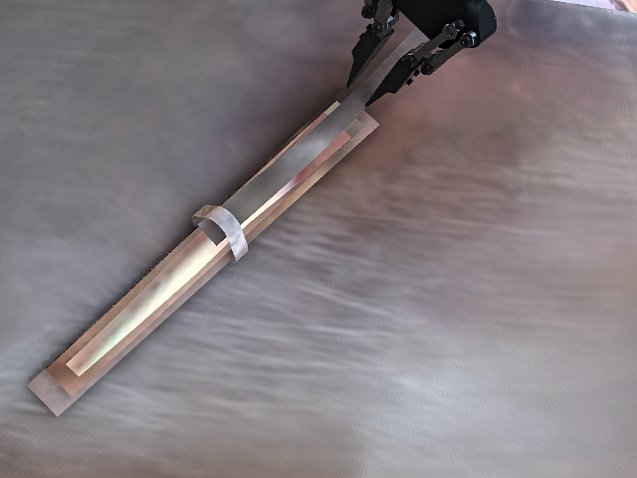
[request] How far away from the viewer does the silvery-white curved band located at 220,218 sit?
[reply] Maybe 719 mm.
[request] How far away from the viewer does pixel 440,61 sit?
[reply] Maybe 717 mm.
[request] How far away from the viewer does pixel 400,180 sit?
[reply] Maybe 805 mm.
